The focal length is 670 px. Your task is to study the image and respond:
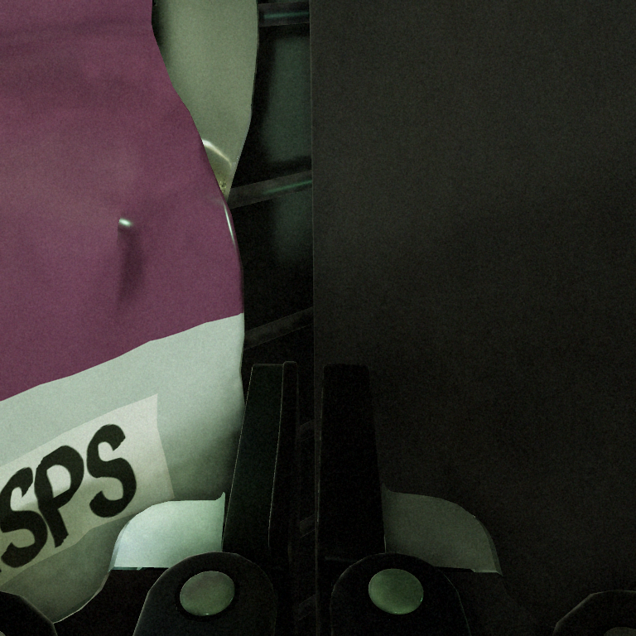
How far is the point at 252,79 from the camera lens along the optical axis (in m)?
0.10

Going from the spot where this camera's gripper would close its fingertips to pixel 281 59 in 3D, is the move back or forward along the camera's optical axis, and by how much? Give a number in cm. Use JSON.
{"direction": "forward", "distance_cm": 4.5}

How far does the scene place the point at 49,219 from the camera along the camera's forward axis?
65 millimetres

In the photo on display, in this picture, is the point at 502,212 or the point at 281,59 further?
the point at 281,59

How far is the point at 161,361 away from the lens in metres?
0.08

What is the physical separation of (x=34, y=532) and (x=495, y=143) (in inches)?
2.72

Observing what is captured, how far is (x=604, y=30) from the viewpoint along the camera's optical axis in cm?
6.2

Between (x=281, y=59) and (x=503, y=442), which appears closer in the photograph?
(x=503, y=442)

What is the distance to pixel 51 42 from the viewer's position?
72 millimetres

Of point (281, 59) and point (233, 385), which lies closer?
point (233, 385)

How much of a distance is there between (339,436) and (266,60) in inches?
3.83

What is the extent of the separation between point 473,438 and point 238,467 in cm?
3.5

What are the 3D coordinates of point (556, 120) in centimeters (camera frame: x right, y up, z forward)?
(2.4, 2.0, 6.9)

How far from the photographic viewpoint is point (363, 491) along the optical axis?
0.08 m

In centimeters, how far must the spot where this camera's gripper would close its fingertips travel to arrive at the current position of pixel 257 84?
8.2

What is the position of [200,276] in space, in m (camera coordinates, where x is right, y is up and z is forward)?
(-0.014, 0.005, 0.079)

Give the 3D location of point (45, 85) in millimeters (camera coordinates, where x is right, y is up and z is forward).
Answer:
(-28, 24, 69)

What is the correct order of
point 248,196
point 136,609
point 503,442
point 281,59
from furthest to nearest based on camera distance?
1. point 281,59
2. point 248,196
3. point 503,442
4. point 136,609

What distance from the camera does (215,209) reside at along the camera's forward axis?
0.250 ft

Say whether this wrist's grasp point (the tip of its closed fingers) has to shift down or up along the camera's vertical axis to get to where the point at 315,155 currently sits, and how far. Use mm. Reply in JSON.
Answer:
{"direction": "up", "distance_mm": 44}

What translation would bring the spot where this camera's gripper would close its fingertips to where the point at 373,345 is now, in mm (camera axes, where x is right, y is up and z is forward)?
(11, 12, 8)

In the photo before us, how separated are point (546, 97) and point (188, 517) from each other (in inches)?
2.35

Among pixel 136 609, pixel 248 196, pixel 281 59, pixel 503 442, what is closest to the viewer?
pixel 136 609

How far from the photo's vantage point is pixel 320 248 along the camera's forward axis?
0.12 metres

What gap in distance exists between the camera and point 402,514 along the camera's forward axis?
7.6cm
